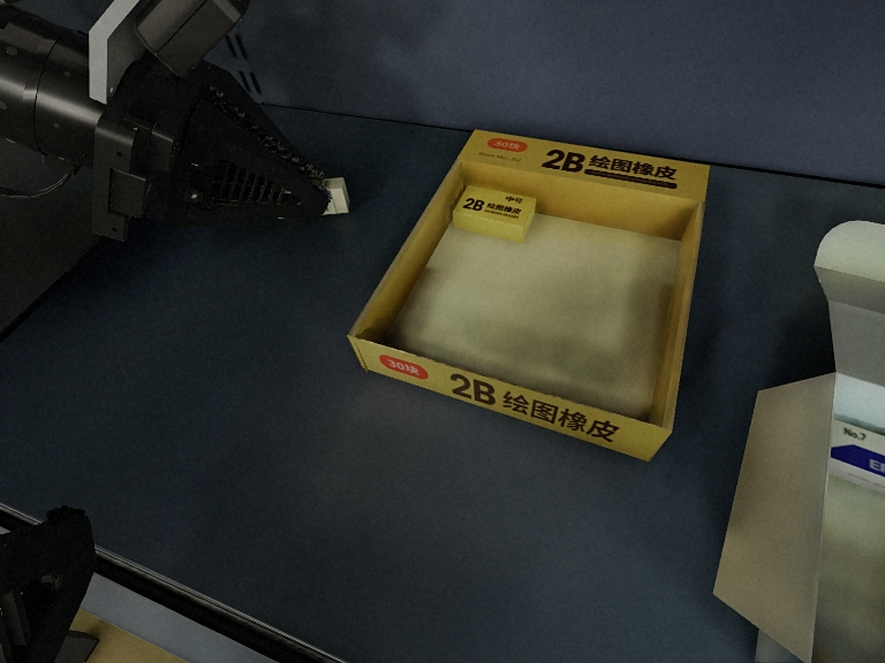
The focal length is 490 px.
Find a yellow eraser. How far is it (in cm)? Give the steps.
Position in the image: (496, 214)
Edge pixels: (457, 204), (531, 221)
Size in the image = √((531 - 457)² + (221 - 204)²) = 76 px
True size ≈ 4.0 cm
Distance = focal length × true size / size in the image = 490 × 4.0 / 76 = 25.8 cm
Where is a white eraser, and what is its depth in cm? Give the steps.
Position in the image: (338, 184)
Edge pixels: (327, 178), (336, 213)
Size in the image = √((336 - 327)² + (213 - 178)²) = 36 px
True size ≈ 2.0 cm
Distance = focal length × true size / size in the image = 490 × 2.0 / 36 = 27.2 cm
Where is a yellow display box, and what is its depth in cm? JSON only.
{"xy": [610, 291], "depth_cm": 23.8}
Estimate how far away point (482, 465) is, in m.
0.194
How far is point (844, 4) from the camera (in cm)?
21.8
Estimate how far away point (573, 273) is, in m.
0.246
